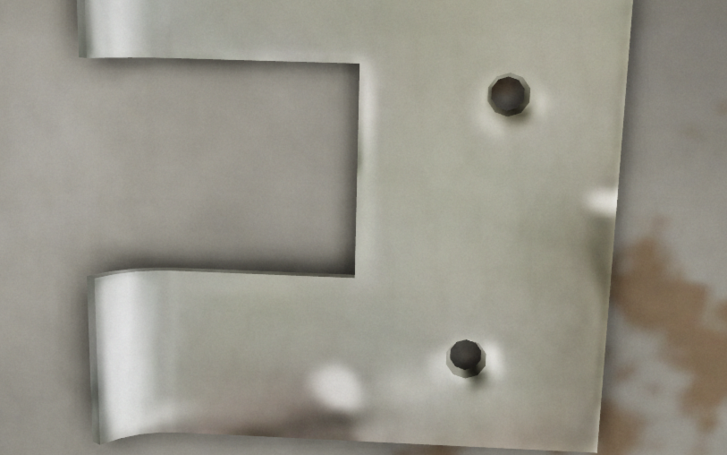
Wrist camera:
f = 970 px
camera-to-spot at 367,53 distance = 0.092 m
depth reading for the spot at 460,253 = 0.095 m
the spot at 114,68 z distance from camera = 0.096 m
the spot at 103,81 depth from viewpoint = 0.096 m
